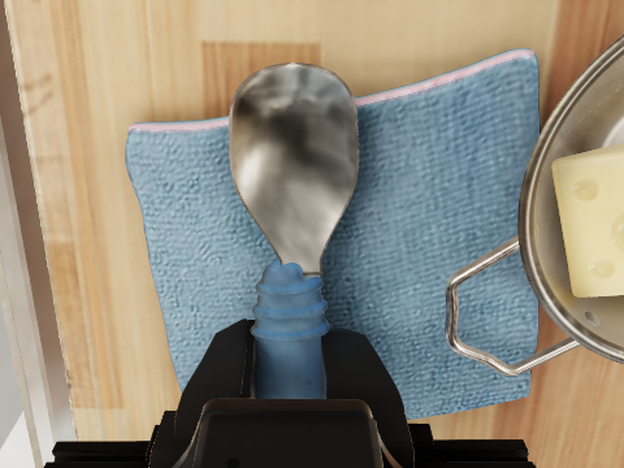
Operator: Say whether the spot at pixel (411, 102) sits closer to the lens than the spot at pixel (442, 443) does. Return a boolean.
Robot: False
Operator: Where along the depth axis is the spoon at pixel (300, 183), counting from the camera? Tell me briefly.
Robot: Maybe 162mm.
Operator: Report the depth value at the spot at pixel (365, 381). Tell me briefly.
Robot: Close to 148mm.
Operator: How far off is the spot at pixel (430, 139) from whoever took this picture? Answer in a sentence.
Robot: The camera is 173mm from the spot at pixel (430, 139).
